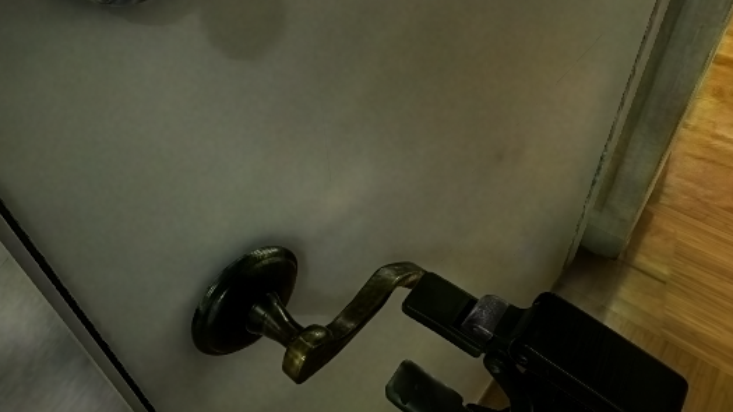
**Question:** Say the depth of the surface at (282, 296). Answer in a sentence.
**Answer:** The camera is separated from the surface at (282, 296) by 11.9 inches.

**Question:** Say the depth of the surface at (649, 109). Answer in a sentence.
**Answer:** As far as I can tell, the surface at (649, 109) is 43.4 inches from the camera.

**Question:** Guess how far the surface at (415, 43) is from the lens. Answer in a sentence.
**Answer:** As far as I can tell, the surface at (415, 43) is 12.7 inches from the camera.

**Question:** What depth would a depth sensor at the camera report for the surface at (245, 101)? Answer in a sentence.
**Answer:** In this image, the depth of the surface at (245, 101) is roughly 9.3 inches.

**Question:** How far does the surface at (680, 281) lie from the point of view of this shot? Answer in a sentence.
**Answer:** The surface at (680, 281) lies at roughly 54.3 inches from the camera.

